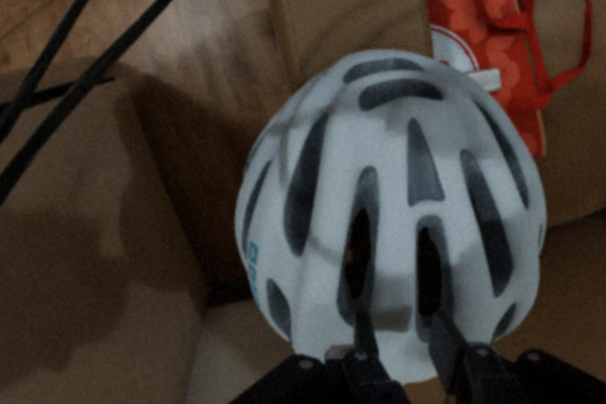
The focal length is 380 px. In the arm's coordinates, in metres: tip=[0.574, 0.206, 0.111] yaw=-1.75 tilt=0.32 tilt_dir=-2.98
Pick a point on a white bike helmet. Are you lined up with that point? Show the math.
White bike helmet: pixel (301, 174)
Where the gripper would land: (391, 310)
Error right in the picture ≈ -0.042 m
Error up in the picture ≈ 0.055 m
Picture right, in the arm's axes = (cos(yaw), sin(yaw)) = (cos(-1.75), sin(-1.75)) = (-0.178, -0.984)
Picture up, in the arm's axes = (-sin(yaw), cos(yaw)) = (0.984, -0.178)
Move = error right * picture right + error up * picture up = -0.042 * (-0.178, -0.984) + 0.055 * (0.984, -0.178) = (0.062, 0.032) m
Target = tip + move = (0.574, 0.206) + (0.062, 0.032) = (0.636, 0.238) m
Distance to move = sqrt(0.062^2 + 0.032^2) = 0.070 m
Lined up (within 0.02 m)? 0.070 >= 0.02, so no
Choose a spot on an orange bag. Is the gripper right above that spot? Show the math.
Orange bag: pixel (461, 0)
Where the gripper would land: (391, 310)
Error right in the picture ≈ 0.161 m
Error up in the picture ≈ 0.191 m
Picture right, in the arm's axes = (cos(yaw), sin(yaw)) = (cos(-1.75), sin(-1.75)) = (-0.178, -0.984)
Picture up, in the arm's axes = (-sin(yaw), cos(yaw)) = (0.984, -0.178)
Move = error right * picture right + error up * picture up = 0.161 * (-0.178, -0.984) + 0.191 * (0.984, -0.178) = (0.159, -0.192) m
Target = tip + move = (0.574, 0.206) + (0.159, -0.192) = (0.733, 0.014) m
Distance to move = sqrt(0.159^2 + (-0.192)^2) = 0.249 m
Lined up (within 0.02 m)? 0.249 >= 0.02, so no
